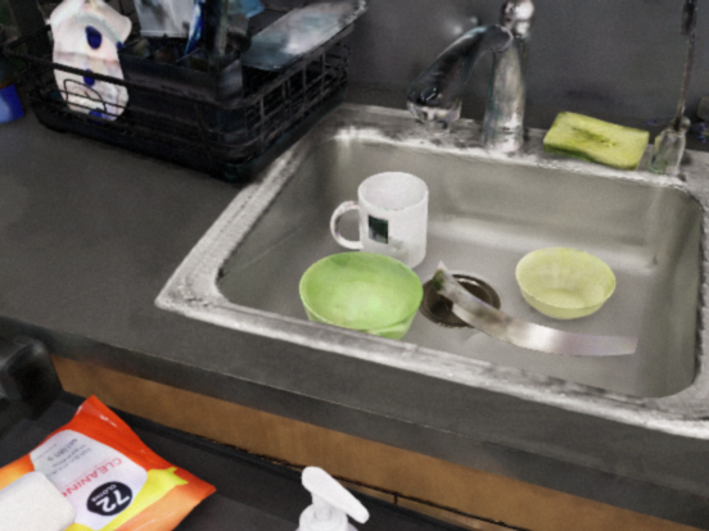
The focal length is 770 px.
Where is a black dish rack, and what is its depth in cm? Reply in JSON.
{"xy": [238, 116], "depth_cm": 90.8}
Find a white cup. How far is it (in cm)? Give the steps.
Location: (393, 200)
Edges: (347, 201), (426, 225)
Apparent span = √((426 - 347)² + (225 - 201)²) = 83 px
True span ≈ 10.4 cm
Distance = focal length × true span / apparent span = 770 × 10.4 / 83 = 96.5 cm
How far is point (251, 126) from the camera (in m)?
1.03
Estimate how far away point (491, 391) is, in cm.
67.3
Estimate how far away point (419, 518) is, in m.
0.62
